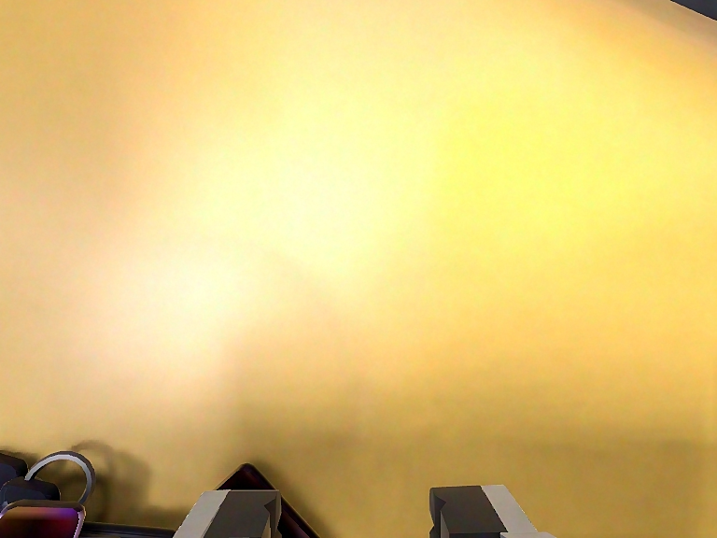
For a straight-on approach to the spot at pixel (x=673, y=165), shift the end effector 11 cm to the right and 9 cm up.
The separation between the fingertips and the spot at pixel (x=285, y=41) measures 15 cm.
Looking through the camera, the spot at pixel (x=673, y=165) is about 14 cm away.
